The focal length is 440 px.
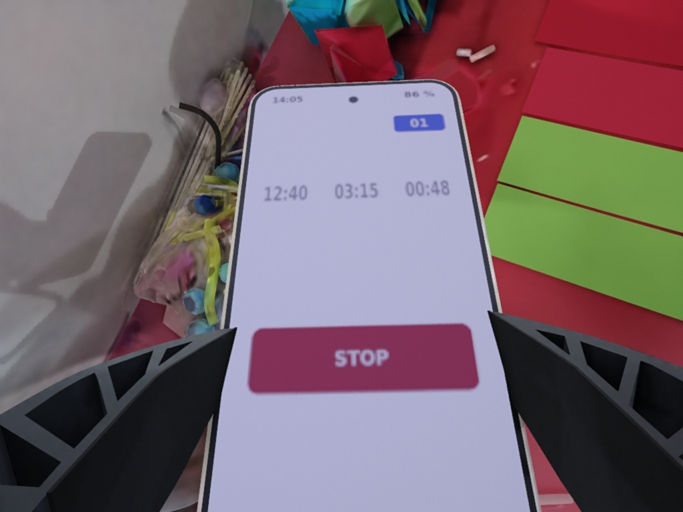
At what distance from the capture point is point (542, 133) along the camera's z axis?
0.459m

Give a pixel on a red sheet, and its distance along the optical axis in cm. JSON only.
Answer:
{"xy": [567, 95], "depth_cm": 45.6}

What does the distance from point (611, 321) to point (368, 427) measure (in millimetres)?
396

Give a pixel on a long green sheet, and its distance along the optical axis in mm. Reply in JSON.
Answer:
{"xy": [623, 252], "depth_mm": 420}

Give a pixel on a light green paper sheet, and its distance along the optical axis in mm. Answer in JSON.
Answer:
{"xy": [544, 155], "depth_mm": 455}

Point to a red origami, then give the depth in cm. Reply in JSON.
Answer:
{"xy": [343, 53], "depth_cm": 45.7}

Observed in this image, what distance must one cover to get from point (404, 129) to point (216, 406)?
0.108 meters

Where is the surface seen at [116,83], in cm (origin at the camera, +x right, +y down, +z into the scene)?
(-20.7, -15.8, 40.4)

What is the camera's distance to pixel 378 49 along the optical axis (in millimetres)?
480

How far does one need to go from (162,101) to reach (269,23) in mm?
193

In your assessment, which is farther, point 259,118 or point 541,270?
point 541,270

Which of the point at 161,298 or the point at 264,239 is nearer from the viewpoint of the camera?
the point at 264,239

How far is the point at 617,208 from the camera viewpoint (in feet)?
1.401

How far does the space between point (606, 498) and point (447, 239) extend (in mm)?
76

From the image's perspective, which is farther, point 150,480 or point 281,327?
point 281,327

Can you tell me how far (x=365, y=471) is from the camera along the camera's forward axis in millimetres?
104

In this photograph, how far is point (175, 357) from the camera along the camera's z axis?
97 millimetres

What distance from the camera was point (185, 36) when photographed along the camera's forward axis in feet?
1.494

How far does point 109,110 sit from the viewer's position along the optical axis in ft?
1.346

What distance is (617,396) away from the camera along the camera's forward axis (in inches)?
2.91

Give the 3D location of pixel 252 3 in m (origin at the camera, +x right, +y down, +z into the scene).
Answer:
(-0.106, -0.299, 0.522)
